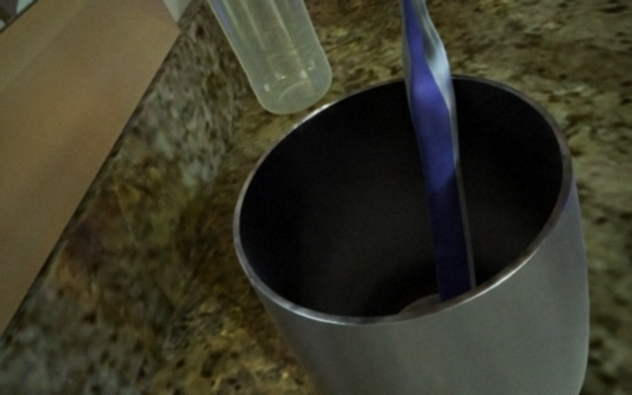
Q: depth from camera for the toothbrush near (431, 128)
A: 12.7 centimetres
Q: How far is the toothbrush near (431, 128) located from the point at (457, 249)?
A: 3.7 centimetres
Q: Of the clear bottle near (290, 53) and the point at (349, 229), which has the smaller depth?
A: The point at (349, 229)
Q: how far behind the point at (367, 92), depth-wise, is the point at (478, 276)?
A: 4.8 centimetres
